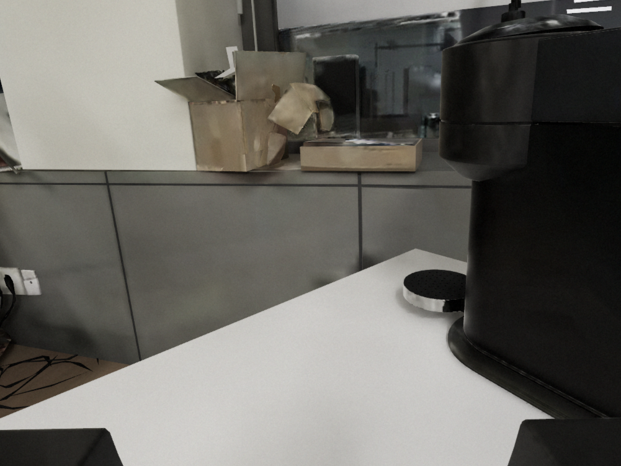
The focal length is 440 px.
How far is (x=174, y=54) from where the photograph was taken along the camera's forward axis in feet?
4.273

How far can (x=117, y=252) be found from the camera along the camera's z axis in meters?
1.616

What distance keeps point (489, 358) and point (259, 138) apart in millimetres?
1094

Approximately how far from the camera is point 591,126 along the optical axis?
306mm

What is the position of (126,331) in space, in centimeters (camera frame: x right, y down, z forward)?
(-72.7, 39.1, 172.5)

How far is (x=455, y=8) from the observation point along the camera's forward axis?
143.2 centimetres

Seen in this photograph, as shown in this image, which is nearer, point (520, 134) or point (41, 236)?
point (520, 134)

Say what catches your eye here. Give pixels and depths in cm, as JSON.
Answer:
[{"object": "flat carton", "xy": [368, 156], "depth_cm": 120.0}, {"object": "round perforated disc", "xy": [409, 296], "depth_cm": 52.1}, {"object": "open carton", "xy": [242, 125], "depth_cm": 128.7}]

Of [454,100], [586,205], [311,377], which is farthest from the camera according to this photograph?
[311,377]

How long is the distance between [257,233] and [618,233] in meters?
1.159

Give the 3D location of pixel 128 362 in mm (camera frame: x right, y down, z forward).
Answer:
(-743, 528, 1776)

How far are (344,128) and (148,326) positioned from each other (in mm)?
1047

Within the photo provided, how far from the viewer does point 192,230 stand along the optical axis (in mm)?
1479

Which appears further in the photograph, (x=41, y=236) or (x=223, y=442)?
(x=41, y=236)

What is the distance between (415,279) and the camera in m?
0.549

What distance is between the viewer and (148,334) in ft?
5.549

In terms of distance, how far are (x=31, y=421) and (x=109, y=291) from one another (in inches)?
55.28

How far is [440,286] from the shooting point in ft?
1.723
